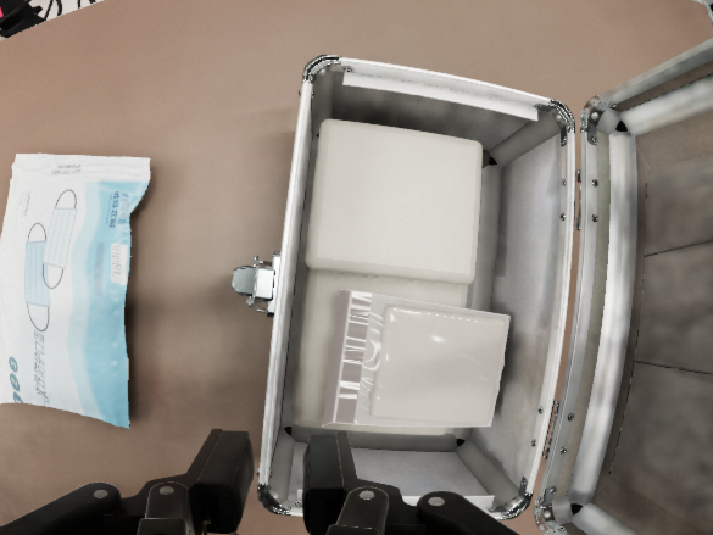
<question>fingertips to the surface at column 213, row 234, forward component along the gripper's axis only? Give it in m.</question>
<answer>The surface at column 213, row 234 is 0.169 meters ahead.</answer>
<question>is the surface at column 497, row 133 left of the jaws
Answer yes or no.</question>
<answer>no</answer>
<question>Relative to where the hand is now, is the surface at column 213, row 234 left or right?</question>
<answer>Left, I think.</answer>
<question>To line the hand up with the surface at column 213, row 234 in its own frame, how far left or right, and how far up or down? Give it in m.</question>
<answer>You'd move 0.065 meters to the left and 0.102 meters up.</answer>
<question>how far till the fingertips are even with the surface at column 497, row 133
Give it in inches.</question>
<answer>4.4 inches in the pointing direction.</answer>
